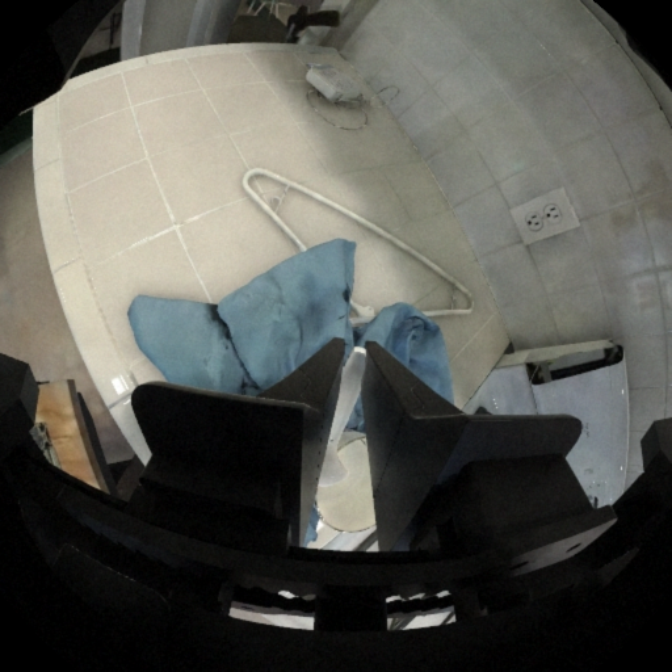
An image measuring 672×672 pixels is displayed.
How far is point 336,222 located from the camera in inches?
14.43

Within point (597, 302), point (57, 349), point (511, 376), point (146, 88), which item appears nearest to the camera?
point (146, 88)

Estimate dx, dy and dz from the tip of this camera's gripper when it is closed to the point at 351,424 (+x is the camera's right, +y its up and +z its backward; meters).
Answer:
(0.009, -0.080, -0.162)

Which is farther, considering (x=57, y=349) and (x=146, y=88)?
(x=57, y=349)

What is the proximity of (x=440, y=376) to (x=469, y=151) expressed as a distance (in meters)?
0.395

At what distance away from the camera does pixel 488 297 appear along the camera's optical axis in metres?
0.517

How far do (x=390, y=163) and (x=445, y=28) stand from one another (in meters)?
0.300

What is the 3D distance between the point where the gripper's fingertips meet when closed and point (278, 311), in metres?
0.170

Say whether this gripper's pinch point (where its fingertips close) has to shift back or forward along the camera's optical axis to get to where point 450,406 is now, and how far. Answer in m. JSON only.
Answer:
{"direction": "back", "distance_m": 0.048}

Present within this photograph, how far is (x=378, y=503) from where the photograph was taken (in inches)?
2.85

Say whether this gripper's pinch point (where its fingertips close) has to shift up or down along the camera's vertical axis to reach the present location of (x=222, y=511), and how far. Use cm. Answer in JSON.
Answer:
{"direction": "down", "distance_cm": 2.2}

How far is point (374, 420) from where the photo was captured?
83 millimetres

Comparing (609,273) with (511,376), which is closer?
(609,273)

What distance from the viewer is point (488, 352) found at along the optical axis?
494mm

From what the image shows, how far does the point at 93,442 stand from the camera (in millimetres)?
312

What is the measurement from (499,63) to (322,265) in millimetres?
452

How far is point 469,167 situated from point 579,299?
30.7 centimetres

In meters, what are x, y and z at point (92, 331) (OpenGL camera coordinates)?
(-0.239, 0.005, -0.216)

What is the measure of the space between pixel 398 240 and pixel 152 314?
0.334 metres

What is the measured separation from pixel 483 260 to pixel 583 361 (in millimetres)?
273

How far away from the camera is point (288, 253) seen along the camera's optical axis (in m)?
0.329

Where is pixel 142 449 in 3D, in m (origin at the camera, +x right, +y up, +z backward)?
(-0.189, -0.111, -0.226)

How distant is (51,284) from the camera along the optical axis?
78.8cm

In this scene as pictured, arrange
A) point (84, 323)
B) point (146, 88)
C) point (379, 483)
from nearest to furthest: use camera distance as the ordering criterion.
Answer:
point (379, 483) < point (84, 323) < point (146, 88)

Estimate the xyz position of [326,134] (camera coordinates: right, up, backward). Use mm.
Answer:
(-15, 315, -381)

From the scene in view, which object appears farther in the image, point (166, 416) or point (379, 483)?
point (379, 483)

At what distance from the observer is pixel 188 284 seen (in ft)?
0.890
